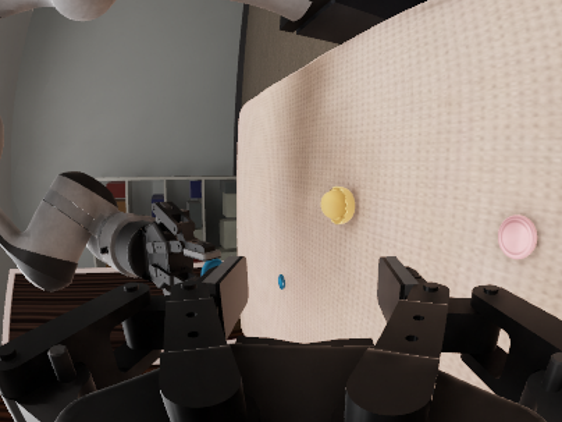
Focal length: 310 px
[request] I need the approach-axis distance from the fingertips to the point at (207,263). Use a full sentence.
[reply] Depth-wise, along the approach, the point at (207,263) lies in front of the fingers by 14.4 cm.
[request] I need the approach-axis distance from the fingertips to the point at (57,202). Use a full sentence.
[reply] Depth-wise, along the approach, the point at (57,202) lies in front of the fingers by 18.9 cm.
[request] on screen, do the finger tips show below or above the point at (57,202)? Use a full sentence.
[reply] The finger tips appear below the point at (57,202) in the photo.
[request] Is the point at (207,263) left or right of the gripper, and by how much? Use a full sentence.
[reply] Lining my fingers up with the point at (207,263) takes a sideways move of 10.4 cm to the left.
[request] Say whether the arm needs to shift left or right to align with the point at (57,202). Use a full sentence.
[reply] To line up with the point at (57,202), the gripper must shift left.
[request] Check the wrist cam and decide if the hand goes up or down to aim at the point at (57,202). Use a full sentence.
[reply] For the fingers to point right at the point at (57,202), the wrist-cam view says move up.
